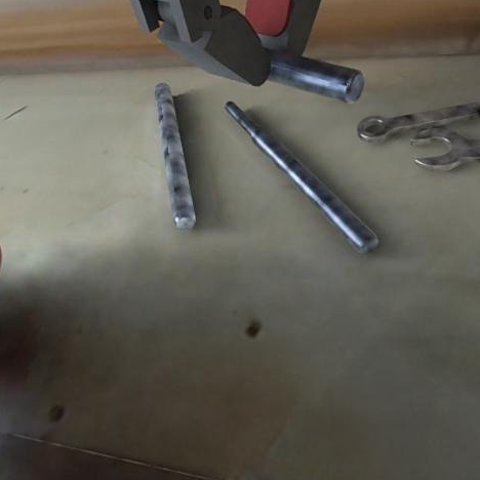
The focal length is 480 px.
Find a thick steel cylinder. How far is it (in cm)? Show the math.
Location: (297, 69)
Edge pixels: (270, 66), (362, 88)
Size in pixels = √((362 - 270)² + (88 - 66)²) = 95 px
Actual size ≈ 5.3 cm
Distance = focal length × actual size / size in pixels = 480 × 5.3 / 95 = 26.8 cm
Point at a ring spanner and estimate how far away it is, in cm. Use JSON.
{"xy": [413, 124], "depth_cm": 28.7}
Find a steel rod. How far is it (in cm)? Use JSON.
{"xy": [363, 233], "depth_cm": 23.4}
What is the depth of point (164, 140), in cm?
31.2
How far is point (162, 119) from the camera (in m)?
0.33
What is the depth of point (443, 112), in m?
0.29
